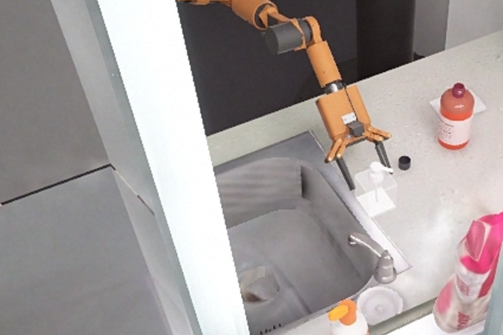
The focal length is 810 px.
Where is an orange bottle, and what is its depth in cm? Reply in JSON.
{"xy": [460, 122], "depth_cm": 164.1}
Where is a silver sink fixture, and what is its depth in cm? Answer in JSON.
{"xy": [385, 272], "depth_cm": 148.7}
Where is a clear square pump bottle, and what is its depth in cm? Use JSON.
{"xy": [385, 194], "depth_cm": 156.5}
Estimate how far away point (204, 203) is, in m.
0.670
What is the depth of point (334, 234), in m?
1.730
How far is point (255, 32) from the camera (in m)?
3.289
